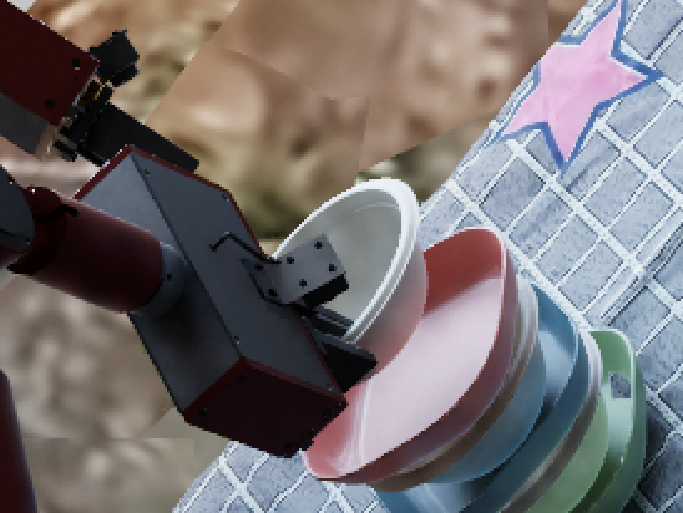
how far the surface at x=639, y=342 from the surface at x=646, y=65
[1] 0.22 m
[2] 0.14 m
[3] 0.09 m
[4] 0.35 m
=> 1
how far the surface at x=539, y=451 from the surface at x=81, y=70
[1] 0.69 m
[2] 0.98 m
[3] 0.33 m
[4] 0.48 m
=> 3
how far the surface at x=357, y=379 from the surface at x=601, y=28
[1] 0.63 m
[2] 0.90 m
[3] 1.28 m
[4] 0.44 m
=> 4
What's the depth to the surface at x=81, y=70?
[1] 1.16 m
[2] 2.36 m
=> 2
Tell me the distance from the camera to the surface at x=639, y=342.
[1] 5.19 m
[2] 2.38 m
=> 2
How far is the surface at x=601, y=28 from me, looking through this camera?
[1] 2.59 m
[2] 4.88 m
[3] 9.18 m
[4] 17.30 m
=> 1
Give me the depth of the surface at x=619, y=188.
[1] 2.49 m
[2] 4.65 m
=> 1
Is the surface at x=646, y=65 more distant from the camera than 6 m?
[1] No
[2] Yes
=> 1
